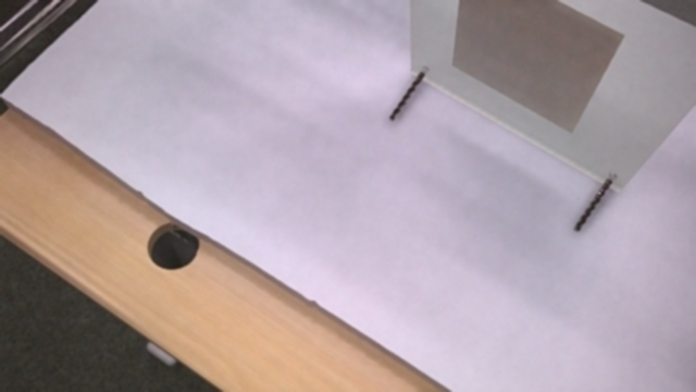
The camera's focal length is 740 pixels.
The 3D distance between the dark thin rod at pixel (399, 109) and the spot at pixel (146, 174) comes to 10.2 in.
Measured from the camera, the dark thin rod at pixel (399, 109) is 29.4 in away.
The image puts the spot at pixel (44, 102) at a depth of 29.4 in.
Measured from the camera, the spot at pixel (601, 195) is 27.7 in away.
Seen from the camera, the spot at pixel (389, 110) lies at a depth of 29.8 in.
